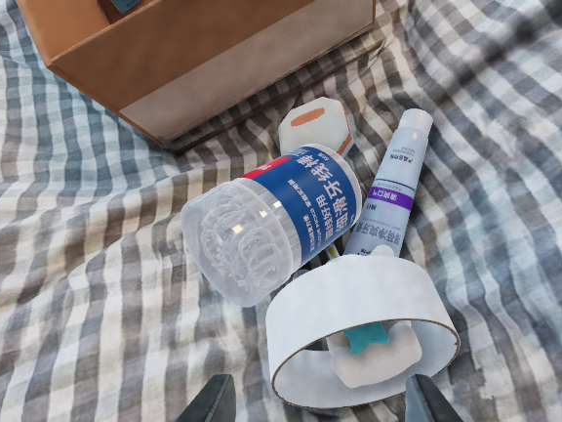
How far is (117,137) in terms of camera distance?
0.289 meters

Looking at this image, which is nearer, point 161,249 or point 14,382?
point 14,382

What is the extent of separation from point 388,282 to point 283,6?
0.574 ft

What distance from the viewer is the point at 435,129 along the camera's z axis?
24.3 cm

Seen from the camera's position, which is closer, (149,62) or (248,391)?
(248,391)

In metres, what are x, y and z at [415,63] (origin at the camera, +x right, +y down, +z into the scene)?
(0.097, -0.107, 0.257)

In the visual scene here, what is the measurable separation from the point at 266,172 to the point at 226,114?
120mm

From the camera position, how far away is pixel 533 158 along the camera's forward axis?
182 millimetres

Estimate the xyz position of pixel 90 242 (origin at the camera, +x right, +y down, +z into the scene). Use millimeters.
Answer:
(-113, 19, 231)

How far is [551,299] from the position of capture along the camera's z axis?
150 mm

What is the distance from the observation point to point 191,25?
206mm

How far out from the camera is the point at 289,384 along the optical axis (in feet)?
0.597

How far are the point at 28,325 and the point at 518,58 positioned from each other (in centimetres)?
30.4

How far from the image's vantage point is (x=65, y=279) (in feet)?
0.702

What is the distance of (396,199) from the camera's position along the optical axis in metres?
0.220

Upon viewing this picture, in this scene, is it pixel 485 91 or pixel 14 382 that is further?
pixel 485 91

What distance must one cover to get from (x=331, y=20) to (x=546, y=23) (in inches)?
5.17

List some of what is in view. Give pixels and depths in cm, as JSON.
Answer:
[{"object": "clear plastic container", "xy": [320, 188], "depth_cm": 19.9}, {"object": "small white tube", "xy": [389, 190], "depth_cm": 22.2}]
